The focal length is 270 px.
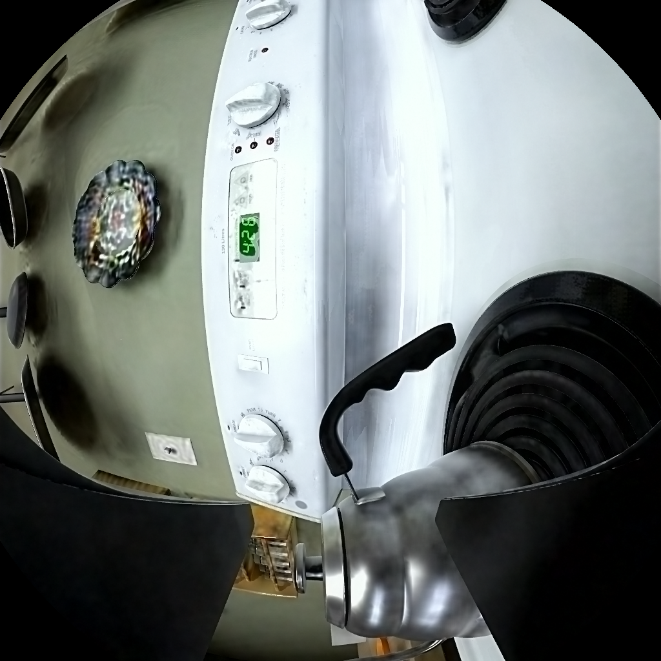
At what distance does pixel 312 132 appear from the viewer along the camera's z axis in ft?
0.608

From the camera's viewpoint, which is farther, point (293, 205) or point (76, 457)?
point (76, 457)

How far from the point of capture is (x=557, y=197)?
3.61 inches

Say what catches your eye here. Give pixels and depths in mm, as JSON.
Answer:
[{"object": "gooseneck kettle", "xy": [379, 536], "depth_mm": 97}, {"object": "large hanging frying pan", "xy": [50, 448], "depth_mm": 279}, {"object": "stove knob", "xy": [257, 436], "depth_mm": 253}, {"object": "decorative plate", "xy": [113, 208], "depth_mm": 325}]

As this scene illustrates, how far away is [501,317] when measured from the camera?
149mm

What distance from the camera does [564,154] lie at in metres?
0.077

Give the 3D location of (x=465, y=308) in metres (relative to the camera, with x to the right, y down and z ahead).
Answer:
(0.112, -0.019, 0.206)

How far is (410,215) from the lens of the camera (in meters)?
0.252

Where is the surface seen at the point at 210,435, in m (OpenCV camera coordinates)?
(-0.221, 0.193, 0.438)

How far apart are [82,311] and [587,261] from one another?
673 millimetres

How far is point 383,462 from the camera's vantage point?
0.325m

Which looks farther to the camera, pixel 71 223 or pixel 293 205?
pixel 71 223

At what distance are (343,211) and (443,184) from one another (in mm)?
101

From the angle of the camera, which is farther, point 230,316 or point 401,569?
point 230,316

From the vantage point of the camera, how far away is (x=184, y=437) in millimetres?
439

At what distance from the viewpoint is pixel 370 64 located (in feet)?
0.680

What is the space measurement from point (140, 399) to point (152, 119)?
52.8cm

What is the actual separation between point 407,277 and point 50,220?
0.719m
